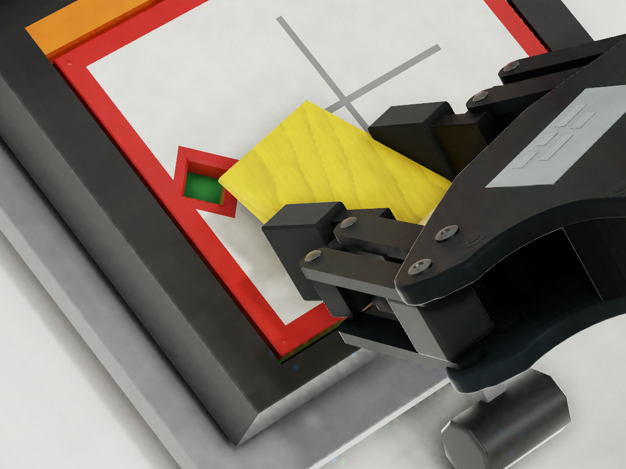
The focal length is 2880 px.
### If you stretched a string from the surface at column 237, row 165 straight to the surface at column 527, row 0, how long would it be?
0.102 m

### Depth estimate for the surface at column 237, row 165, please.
0.576 m

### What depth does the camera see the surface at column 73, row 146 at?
0.596 m

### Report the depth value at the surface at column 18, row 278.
0.631 m

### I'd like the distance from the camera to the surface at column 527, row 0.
0.646 m

